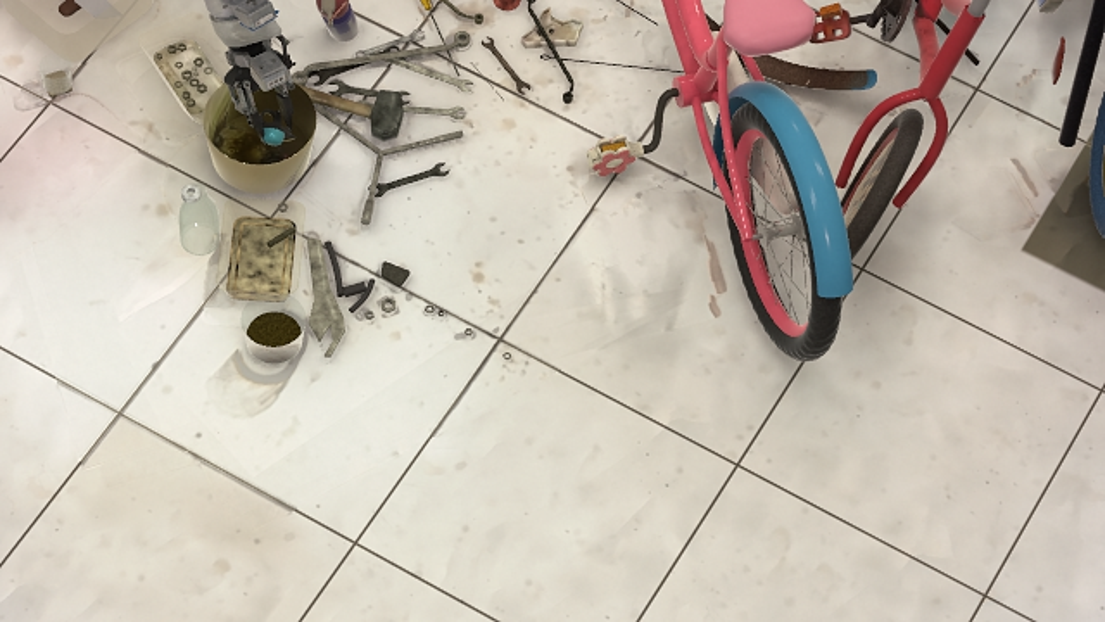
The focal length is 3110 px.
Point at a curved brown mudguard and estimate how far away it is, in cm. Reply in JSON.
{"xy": [824, 82], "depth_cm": 466.8}
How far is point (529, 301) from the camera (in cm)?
445.4
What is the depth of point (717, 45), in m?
4.346
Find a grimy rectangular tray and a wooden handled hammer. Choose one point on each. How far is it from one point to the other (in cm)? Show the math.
Grimy rectangular tray: at (266, 265), depth ≈ 445.6 cm
Wooden handled hammer: at (384, 121), depth ≈ 457.1 cm
Difference across the image ≈ 26.7 cm
Depth difference = 457.1 − 445.6 = 11.5 cm
Distance = √(difference across the image² + depth difference²) = √(26.7² + 11.5²) = 29.1 cm
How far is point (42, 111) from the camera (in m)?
4.579
